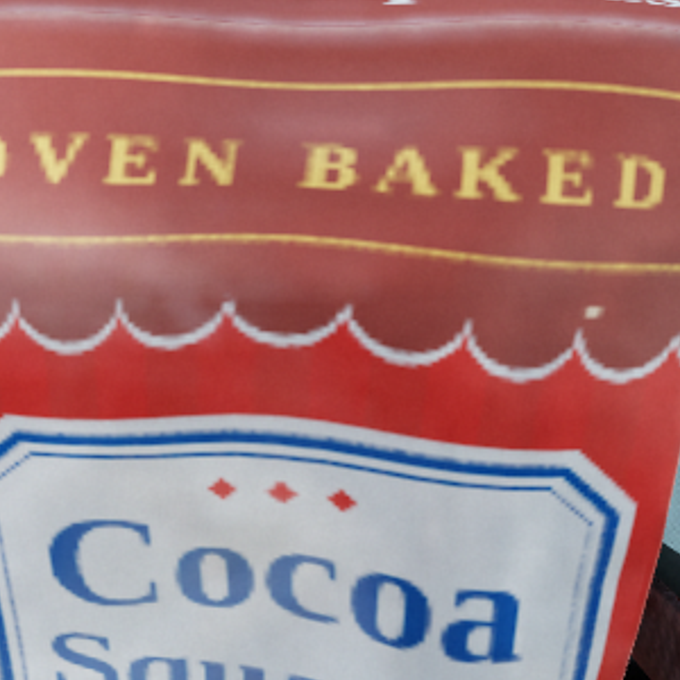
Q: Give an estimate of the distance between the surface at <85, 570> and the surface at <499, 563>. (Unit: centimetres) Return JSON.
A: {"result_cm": 3.1}
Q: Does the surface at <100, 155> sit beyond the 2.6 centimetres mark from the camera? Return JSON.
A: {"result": true}
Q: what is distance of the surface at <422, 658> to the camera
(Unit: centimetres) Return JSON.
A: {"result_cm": 5.6}
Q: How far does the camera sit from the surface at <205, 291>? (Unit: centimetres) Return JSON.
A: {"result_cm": 4.5}
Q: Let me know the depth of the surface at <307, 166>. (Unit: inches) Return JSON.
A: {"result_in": 1.7}
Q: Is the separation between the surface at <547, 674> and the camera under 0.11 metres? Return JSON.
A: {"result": true}
